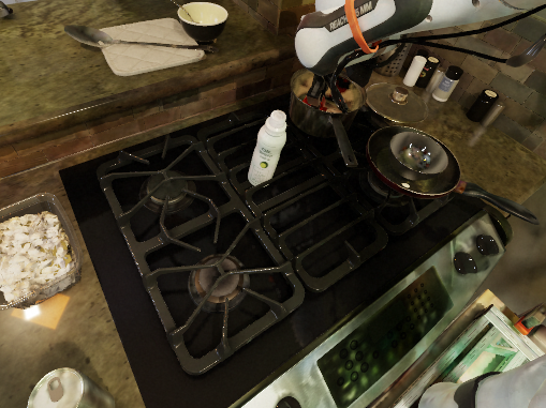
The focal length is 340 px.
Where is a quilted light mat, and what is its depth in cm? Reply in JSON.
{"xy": [134, 58], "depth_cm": 73.7}
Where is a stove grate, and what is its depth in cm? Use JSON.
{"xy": [294, 193], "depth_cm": 72.5}
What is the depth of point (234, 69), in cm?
78.0
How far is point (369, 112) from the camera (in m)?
0.902
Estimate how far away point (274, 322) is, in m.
0.545
